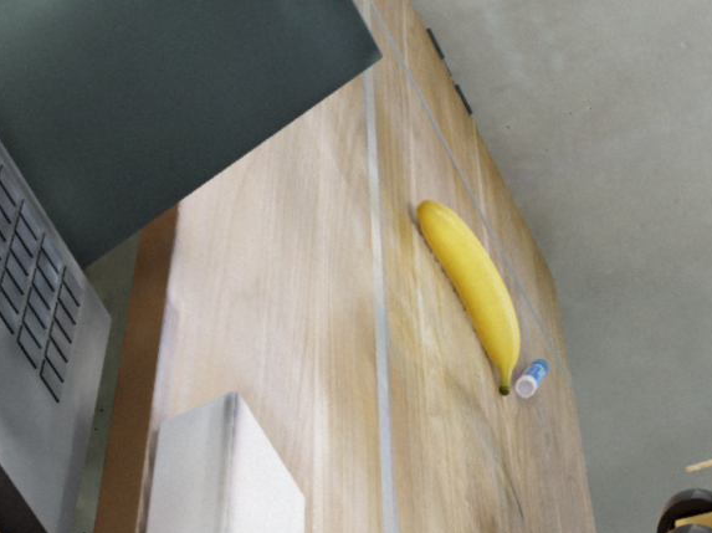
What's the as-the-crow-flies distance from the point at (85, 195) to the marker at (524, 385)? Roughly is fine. ~1.0 m
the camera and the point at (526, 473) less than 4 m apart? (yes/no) yes
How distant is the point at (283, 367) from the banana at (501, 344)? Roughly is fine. ~0.6 m
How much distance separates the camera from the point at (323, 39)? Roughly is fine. The point at (323, 39) sits about 1.2 m away.
